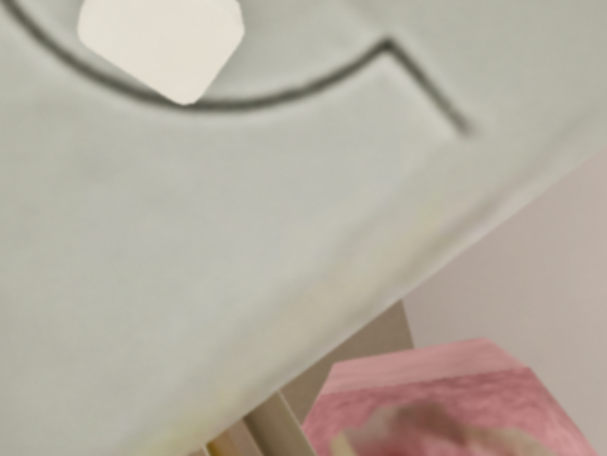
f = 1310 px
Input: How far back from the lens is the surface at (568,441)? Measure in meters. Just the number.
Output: 0.606
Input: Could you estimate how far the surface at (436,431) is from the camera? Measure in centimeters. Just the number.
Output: 60.3
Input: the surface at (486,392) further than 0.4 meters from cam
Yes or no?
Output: Yes
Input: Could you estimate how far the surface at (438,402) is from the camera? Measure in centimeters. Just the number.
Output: 62.1
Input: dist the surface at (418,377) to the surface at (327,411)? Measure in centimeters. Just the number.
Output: 5.7
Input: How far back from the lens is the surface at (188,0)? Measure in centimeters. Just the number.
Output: 16.0
